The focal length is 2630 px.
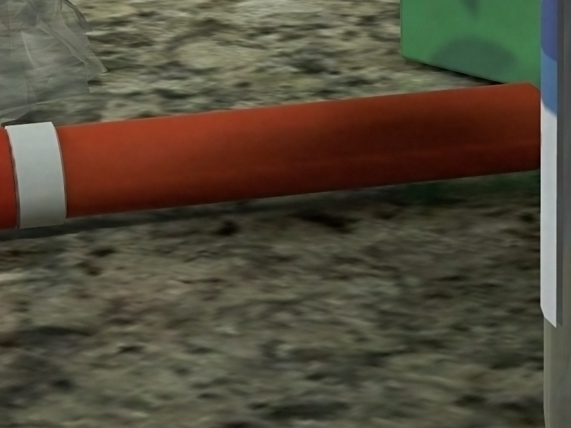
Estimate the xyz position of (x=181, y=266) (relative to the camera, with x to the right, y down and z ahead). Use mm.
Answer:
(-18, 9, 445)

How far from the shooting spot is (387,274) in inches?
17.25

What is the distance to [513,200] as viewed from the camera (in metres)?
0.475

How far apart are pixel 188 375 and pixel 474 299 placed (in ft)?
0.179

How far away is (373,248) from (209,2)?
188 mm

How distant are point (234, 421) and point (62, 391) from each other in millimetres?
29

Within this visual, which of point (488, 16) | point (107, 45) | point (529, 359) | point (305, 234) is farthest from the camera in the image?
point (107, 45)

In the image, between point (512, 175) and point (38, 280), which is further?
point (512, 175)

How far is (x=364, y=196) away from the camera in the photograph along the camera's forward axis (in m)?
0.479

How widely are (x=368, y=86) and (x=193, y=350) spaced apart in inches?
6.12

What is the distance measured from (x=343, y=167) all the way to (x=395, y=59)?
0.354 ft

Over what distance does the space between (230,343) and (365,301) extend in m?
0.028

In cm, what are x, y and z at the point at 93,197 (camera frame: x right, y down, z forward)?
(-3.3, -0.3, 45.8)

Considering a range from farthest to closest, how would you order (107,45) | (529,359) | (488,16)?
(107,45), (488,16), (529,359)

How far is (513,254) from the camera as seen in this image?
446 millimetres

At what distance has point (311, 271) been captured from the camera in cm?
44.1

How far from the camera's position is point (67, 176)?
455 millimetres

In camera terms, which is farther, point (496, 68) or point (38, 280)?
point (496, 68)

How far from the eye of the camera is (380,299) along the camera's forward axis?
1.401 feet

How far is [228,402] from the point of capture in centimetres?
38.6

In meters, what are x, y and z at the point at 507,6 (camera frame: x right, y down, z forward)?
(0.045, -0.042, 0.538)

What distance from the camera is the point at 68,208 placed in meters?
0.459
